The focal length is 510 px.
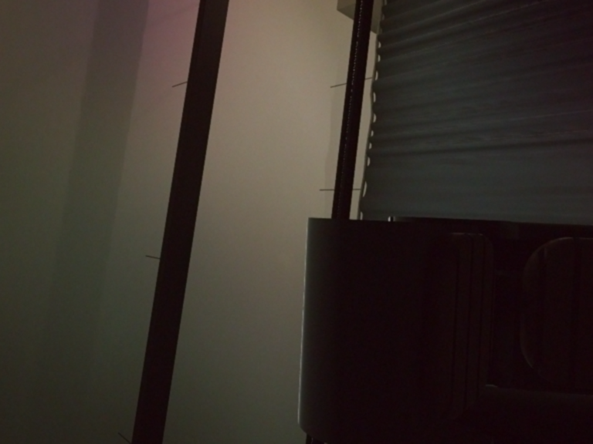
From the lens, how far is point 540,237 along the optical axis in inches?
2.45

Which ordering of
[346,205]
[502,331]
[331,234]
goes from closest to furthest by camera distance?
[331,234], [502,331], [346,205]

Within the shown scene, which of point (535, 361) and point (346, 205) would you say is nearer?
point (535, 361)

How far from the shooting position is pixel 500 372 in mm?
64

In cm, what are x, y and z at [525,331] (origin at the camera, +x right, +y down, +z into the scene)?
(2.7, 1.3, 6.1)

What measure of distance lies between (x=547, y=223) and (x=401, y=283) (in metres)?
0.030

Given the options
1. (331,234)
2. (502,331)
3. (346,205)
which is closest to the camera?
(331,234)

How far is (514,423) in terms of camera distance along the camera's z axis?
2.46 inches

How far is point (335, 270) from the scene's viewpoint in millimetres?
44

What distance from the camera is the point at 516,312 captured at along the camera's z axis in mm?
63

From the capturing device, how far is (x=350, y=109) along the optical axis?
1.539m

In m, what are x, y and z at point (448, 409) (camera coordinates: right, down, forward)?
(0.014, 0.017, 0.046)

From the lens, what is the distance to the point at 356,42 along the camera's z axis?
1.571 m

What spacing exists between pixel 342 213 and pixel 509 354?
1464mm

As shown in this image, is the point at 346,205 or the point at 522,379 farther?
the point at 346,205

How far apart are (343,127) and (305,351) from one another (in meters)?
1.542

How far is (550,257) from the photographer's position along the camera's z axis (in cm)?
6.0

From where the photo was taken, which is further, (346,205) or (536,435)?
(346,205)

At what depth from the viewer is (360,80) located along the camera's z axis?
156.3cm

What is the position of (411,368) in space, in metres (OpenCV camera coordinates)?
(0.010, 0.013, 0.044)
